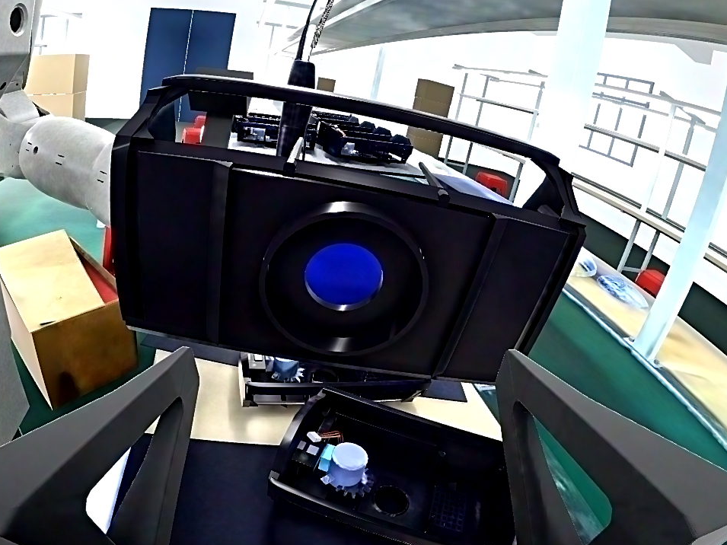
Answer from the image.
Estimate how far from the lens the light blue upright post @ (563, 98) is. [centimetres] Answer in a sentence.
The distance between the lens and the light blue upright post @ (563, 98) is 36.5 cm.
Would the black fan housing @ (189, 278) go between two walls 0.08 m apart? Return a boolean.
false
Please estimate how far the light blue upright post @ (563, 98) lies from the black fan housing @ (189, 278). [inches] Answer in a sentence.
Measured point to point, the light blue upright post @ (563, 98) and the black fan housing @ (189, 278) are 16.1 in apart.
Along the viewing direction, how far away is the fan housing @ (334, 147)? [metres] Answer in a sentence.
From the viewpoint of this photo, the fan housing @ (334, 147) is 0.883 m away.
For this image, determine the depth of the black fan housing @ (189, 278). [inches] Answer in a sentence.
The depth of the black fan housing @ (189, 278) is 6.1 in.
